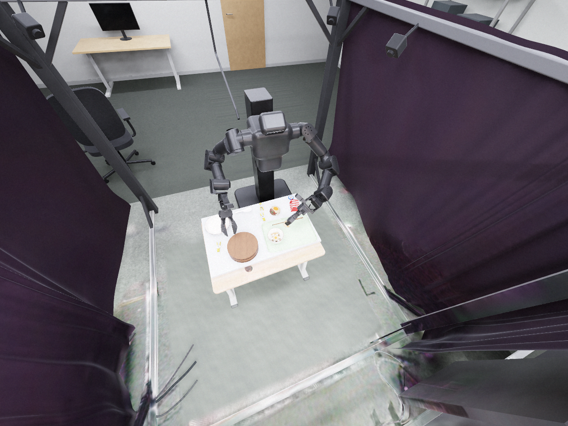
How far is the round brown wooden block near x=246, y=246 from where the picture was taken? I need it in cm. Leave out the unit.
141
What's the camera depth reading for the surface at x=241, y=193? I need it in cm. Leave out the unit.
218
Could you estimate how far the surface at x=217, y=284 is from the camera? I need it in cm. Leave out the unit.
133
